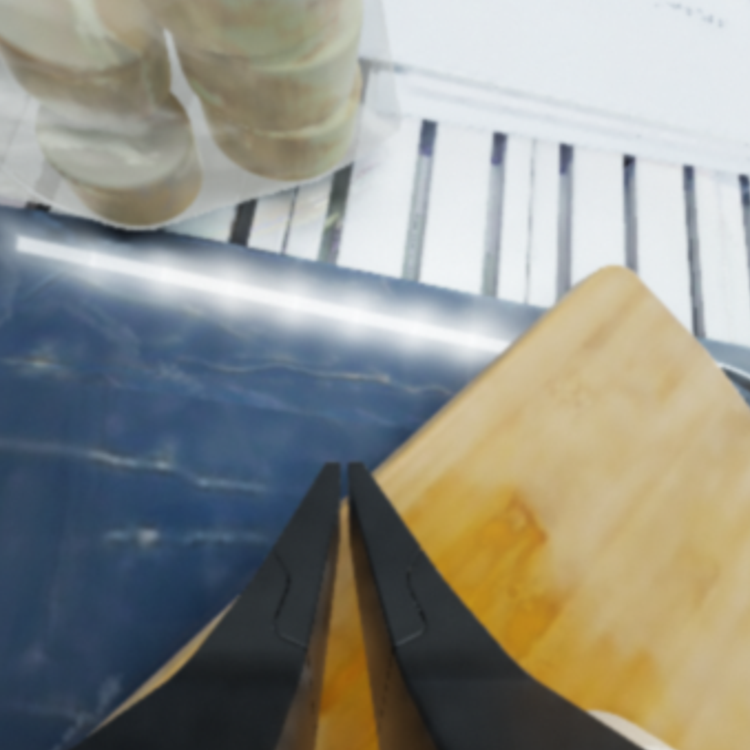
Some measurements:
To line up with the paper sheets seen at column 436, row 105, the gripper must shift right.
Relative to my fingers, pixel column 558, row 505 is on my right.
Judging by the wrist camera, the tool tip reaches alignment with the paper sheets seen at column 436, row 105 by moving up.
